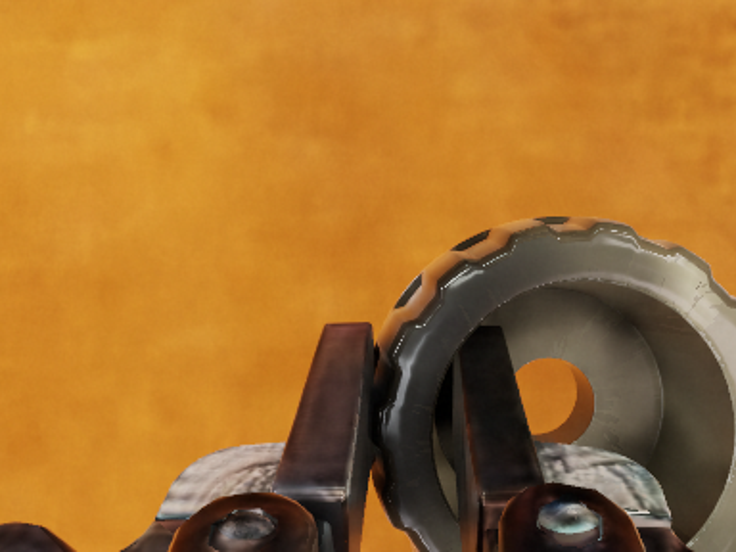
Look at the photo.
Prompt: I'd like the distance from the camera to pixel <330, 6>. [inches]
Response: 8.3 in.

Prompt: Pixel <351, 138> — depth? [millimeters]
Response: 206 mm.

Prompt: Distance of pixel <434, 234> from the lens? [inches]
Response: 7.9 in.

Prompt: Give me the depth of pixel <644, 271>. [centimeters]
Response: 8.6 cm.

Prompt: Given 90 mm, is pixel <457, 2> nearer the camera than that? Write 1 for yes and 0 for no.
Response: 0

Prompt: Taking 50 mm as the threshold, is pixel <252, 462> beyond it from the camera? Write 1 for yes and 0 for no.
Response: 1

